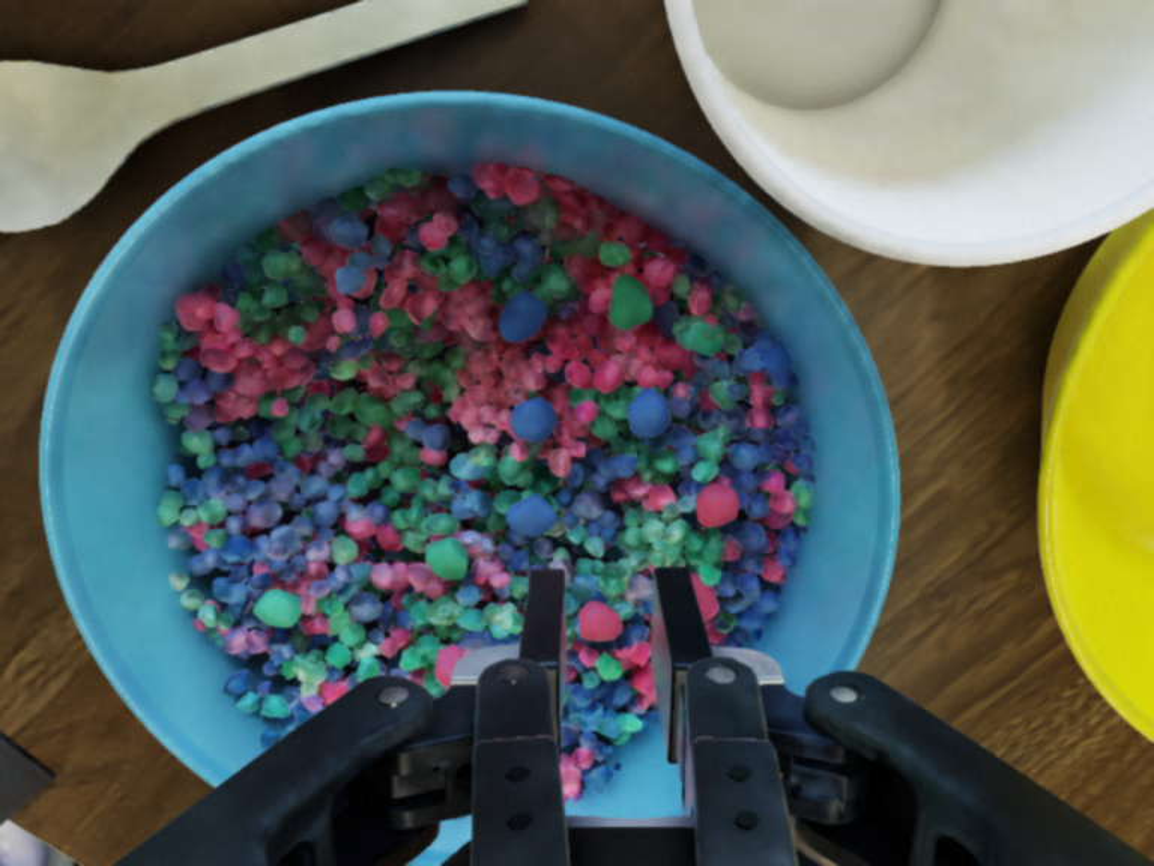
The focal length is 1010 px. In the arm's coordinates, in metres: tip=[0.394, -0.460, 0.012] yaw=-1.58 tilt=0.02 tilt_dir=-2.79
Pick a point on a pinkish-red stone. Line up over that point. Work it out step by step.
Pinkish-red stone: at (595, 612)
Going straight down, the gripper lands at: (604, 540)
Gap right in the image ≈ -0.002 m
Gap up in the image ≈ -0.013 m
Image right, in the arm's axes = (cos(yaw), sin(yaw)) = (cos(-1.58), sin(-1.58)) = (-0.009, -1.000)
Image up, in the arm's axes = (-sin(yaw), cos(yaw)) = (1.000, -0.009)
Move = gap right × image right + gap up × image up = -0.002 × (-0.009, -1.000) + (-0.013) × (1.000, -0.009) = (-0.013, 0.002) m
Target = tip + move = (0.394, -0.460) + (-0.013, 0.002) = (0.381, -0.458) m
Length of the move = √((-0.013)² + 0.002²) = 0.013 m
Lined up to begin with (within 0.02 m)? 0.013 < 0.02, so yes
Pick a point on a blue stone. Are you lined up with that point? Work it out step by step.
Blue stone: at (646, 409)
Going straight down, the gripper lands at: (604, 540)
Gap right in the image ≈ 0.009 m
Gap up in the image ≈ 0.036 m
Image right, in the arm's axes = (cos(yaw), sin(yaw)) = (cos(-1.58), sin(-1.58)) = (-0.009, -1.000)
Image up, in the arm's axes = (-sin(yaw), cos(yaw)) = (1.000, -0.009)
Move = gap right × image right + gap up × image up = 0.009 × (-0.009, -1.000) + 0.036 × (1.000, -0.009) = (0.036, -0.009) m
Target = tip + move = (0.394, -0.460) + (0.036, -0.009) = (0.430, -0.469) m
Length of the move = √(0.036² + (-0.009)²) = 0.037 m
Lined up (within 0.02 m)? 0.037 ≥ 0.02, so no
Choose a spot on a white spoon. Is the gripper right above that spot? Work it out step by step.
White spoon: at (68, 137)
Going straight down, the gripper lands at: (604, 540)
Gap right in the image ≈ -0.127 m
Gap up in the image ≈ 0.090 m
Image right, in the arm's axes = (cos(yaw), sin(yaw)) = (cos(-1.58), sin(-1.58)) = (-0.009, -1.000)
Image up, in the arm's axes = (-sin(yaw), cos(yaw)) = (1.000, -0.009)
Move = gap right × image right + gap up × image up = -0.127 × (-0.009, -1.000) + 0.090 × (1.000, -0.009) = (0.091, 0.126) m
Target = tip + move = (0.394, -0.460) + (0.091, 0.126) = (0.485, -0.334) m
Length of the move = √(0.091² + 0.126²) = 0.155 m
Lined up (within 0.02 m)? 0.155 ≥ 0.02, so no
